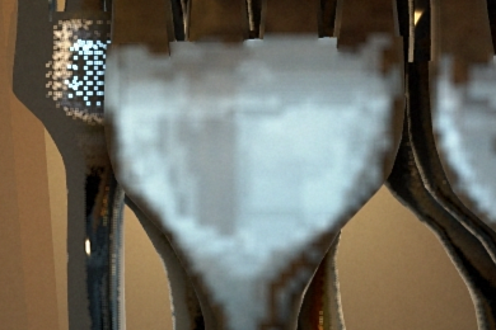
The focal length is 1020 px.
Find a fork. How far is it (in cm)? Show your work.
Position in the image: (299, 146)
Opposite edges: (109, 157), (395, 157)
Apparent span = 395 − 109 = 286 px
Physical span ≈ 2.3 cm
Depth = focal length × physical span / apparent span = 1020 × 2.3 / 286 = 8.2 cm
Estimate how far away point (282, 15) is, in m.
0.09
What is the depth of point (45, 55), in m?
0.10
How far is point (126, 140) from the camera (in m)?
0.08
